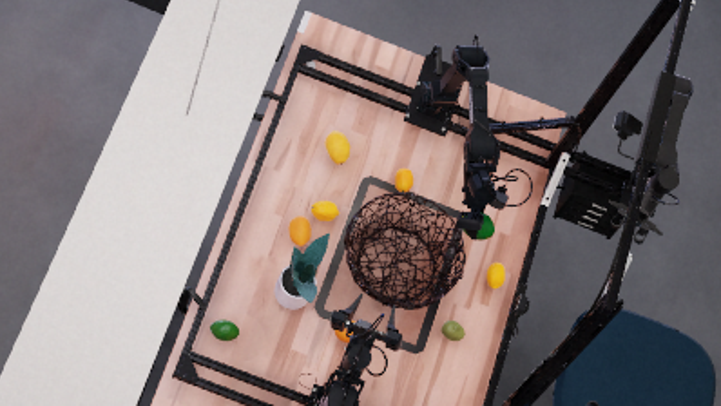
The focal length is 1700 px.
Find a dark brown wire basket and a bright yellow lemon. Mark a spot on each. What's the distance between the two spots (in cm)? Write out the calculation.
Dark brown wire basket: at (348, 258), depth ≈ 426.9 cm
Bright yellow lemon: at (337, 151), depth ≈ 447.3 cm
Difference across the image ≈ 25.8 cm
Depth difference = 447.3 - 426.9 = 20.4 cm
Distance = √(difference across the image² + depth difference²) = √(25.8² + 20.4²) = 32.9 cm
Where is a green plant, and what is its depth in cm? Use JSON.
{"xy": [301, 281], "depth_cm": 425.5}
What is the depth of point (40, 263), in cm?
509.1
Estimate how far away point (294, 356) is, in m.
4.24
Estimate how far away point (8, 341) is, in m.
4.96
